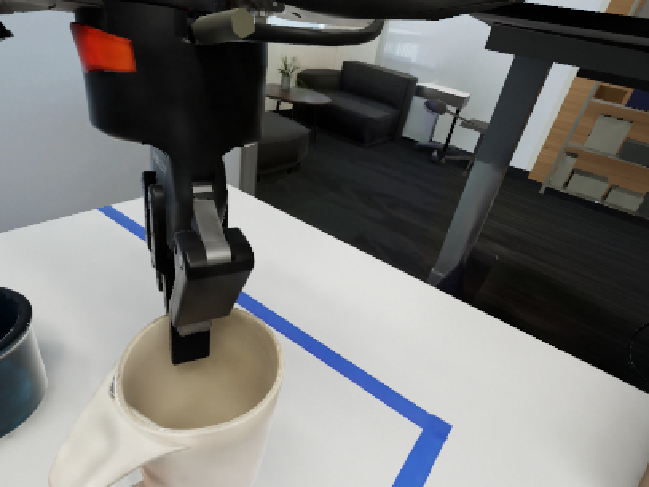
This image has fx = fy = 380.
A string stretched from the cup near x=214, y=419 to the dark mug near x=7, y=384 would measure 0.177 metres.
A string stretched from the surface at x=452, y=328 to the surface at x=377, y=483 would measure 0.262 metres.
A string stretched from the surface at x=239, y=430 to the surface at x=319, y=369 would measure 0.269 metres.
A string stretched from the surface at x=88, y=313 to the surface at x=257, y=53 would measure 0.413 metres.
